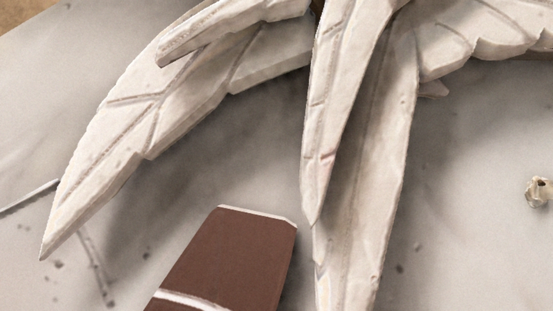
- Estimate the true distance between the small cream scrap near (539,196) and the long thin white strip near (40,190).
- 29.6 cm
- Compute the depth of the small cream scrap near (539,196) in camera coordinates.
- 17.3 cm
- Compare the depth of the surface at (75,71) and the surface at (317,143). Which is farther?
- the surface at (75,71)
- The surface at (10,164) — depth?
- 18.4 cm
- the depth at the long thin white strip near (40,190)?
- 18.0 cm
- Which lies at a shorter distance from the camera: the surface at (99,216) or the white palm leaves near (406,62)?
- the white palm leaves near (406,62)
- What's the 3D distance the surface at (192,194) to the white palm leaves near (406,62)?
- 14.1 cm
